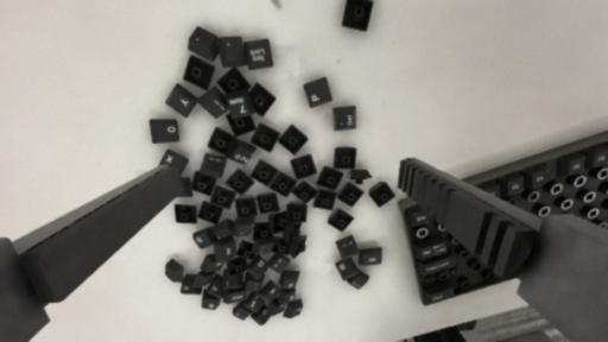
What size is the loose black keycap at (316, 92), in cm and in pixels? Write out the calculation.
Real size ≈ 1.9 cm
Opposite edges: (306, 96), (330, 88)
Size in pixels = √((330 - 306)² + (96 - 88)²) = 25 px
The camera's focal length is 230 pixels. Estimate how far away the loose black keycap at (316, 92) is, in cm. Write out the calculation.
Distance = focal length × real size / size in pixels = 230 × 1.9 / 25 = 17.5 cm
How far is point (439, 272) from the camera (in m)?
0.229
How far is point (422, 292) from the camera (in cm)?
23.6
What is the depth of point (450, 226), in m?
0.066
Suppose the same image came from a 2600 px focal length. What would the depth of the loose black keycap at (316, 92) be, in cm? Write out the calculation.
Distance = focal length × real size / size in pixels = 2600 × 1.9 / 25 = 197.6 cm
